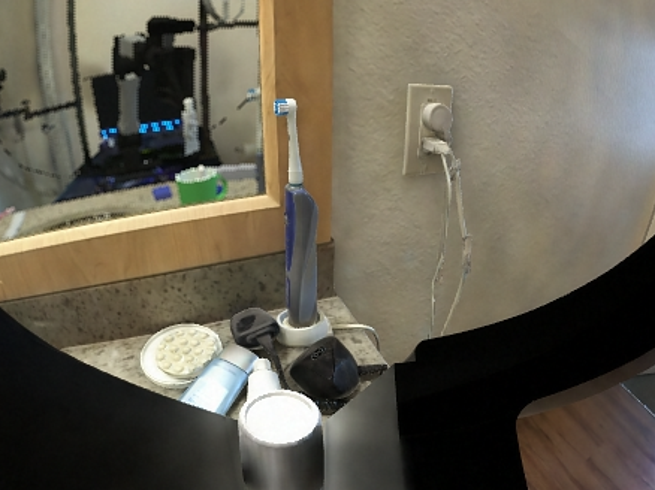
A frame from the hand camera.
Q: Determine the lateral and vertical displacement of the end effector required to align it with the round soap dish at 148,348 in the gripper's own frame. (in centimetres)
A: Left by 17.5 cm, down by 12.3 cm
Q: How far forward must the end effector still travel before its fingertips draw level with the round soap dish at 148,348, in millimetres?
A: About 266 mm
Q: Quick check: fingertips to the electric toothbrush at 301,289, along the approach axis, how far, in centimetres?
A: About 27.5 cm
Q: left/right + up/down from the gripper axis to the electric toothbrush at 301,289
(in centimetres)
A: Left by 0.6 cm, down by 5.2 cm
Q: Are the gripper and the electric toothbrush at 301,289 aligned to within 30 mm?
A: No
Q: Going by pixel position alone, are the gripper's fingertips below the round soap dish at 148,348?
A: Yes
